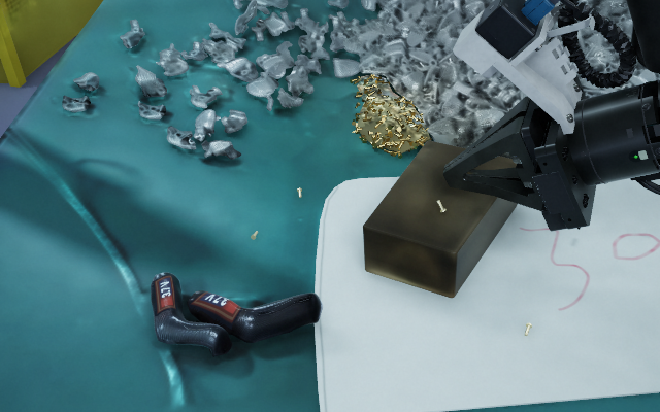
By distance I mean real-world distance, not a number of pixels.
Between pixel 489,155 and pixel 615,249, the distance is 14.7 centimeters.
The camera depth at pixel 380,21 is 90.9 centimeters.
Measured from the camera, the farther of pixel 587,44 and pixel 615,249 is pixel 587,44.
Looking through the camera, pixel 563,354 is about 52.1 centimeters away.
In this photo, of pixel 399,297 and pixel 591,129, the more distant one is pixel 399,297.
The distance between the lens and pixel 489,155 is 53.0 centimeters.
